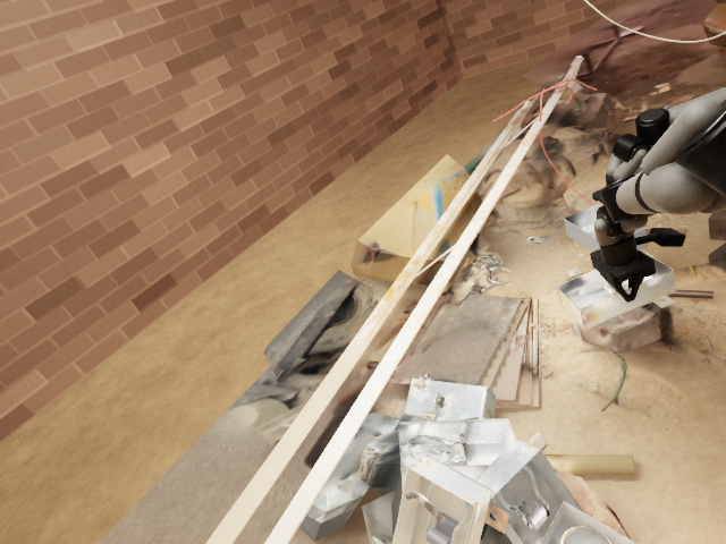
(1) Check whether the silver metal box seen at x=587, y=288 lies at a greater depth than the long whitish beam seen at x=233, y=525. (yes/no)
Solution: Yes.
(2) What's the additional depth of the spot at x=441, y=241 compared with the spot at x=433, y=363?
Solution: About 19.6 cm.
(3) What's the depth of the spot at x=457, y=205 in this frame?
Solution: About 122.7 cm.
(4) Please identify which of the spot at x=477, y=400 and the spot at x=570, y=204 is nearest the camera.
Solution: The spot at x=477, y=400.
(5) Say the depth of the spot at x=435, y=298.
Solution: About 78.8 cm.
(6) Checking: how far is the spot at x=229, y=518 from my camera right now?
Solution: About 72.3 cm.
